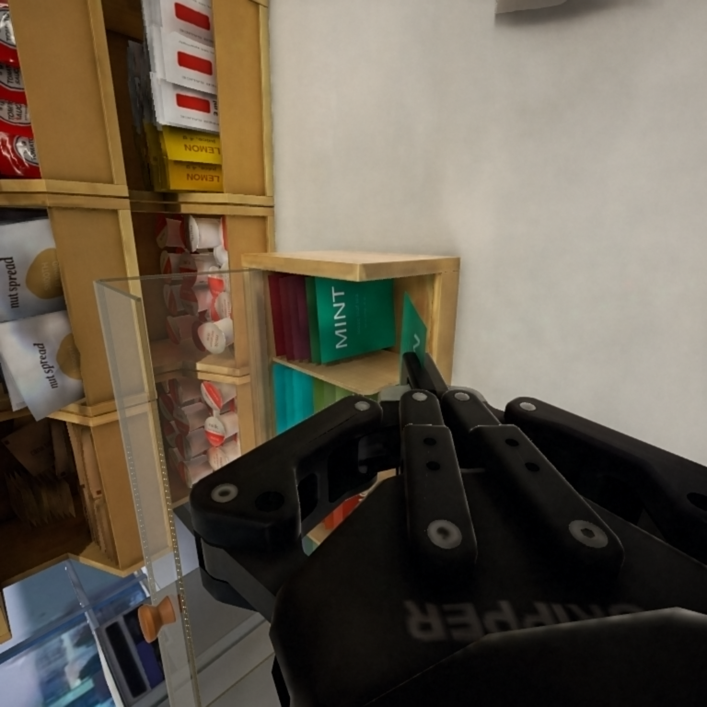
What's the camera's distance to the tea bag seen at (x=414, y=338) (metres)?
0.163

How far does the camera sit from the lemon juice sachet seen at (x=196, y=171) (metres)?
0.352

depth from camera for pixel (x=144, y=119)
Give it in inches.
13.1

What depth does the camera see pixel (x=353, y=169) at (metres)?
0.311

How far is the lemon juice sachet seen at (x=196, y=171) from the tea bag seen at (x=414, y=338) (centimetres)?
29.5

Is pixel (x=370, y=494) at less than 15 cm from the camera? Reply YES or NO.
YES

